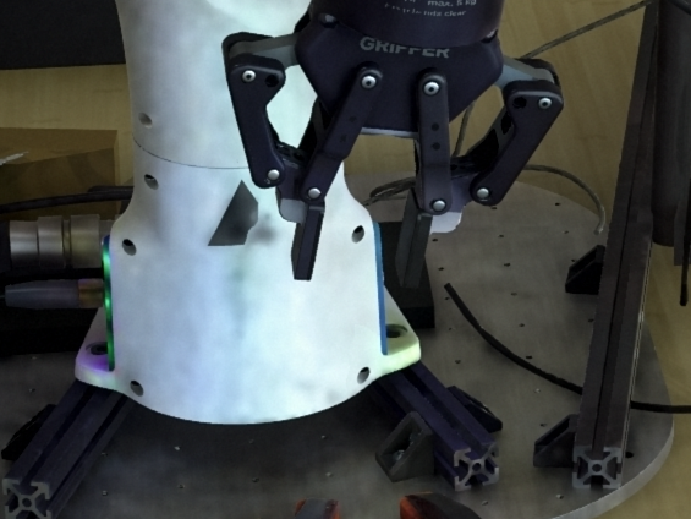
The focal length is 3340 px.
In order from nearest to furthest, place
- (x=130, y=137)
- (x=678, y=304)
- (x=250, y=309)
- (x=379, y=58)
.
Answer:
(x=379, y=58) < (x=250, y=309) < (x=678, y=304) < (x=130, y=137)

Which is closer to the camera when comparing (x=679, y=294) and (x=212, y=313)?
(x=212, y=313)

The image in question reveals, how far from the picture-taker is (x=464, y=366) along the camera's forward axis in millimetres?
1883

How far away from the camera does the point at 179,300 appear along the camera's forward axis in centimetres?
174.8

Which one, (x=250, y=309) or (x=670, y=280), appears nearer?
(x=250, y=309)

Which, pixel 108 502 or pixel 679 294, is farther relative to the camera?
pixel 679 294

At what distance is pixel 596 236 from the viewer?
2030 millimetres

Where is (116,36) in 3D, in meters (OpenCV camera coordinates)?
(-0.159, -0.155, 2.321)

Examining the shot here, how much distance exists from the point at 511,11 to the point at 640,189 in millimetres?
380

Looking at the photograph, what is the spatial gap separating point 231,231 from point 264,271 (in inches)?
1.11

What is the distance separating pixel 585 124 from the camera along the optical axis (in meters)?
2.212

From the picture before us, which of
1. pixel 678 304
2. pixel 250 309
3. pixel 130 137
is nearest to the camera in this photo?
pixel 250 309

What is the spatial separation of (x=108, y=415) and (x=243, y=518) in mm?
128

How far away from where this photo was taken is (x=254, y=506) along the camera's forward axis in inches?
68.91

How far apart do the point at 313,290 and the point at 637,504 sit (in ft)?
0.671

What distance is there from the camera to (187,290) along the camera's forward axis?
5.721 feet

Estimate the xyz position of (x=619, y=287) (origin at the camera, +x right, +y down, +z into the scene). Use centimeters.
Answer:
(15.8, 1.6, 192.8)

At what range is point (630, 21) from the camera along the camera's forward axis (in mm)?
2376

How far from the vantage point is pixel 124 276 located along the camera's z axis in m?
1.768

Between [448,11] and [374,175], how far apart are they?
84.3cm

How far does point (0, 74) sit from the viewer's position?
7.611 feet

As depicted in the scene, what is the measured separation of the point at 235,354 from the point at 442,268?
0.921 feet

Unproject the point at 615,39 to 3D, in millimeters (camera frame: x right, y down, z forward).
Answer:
(190, -154, 2345)
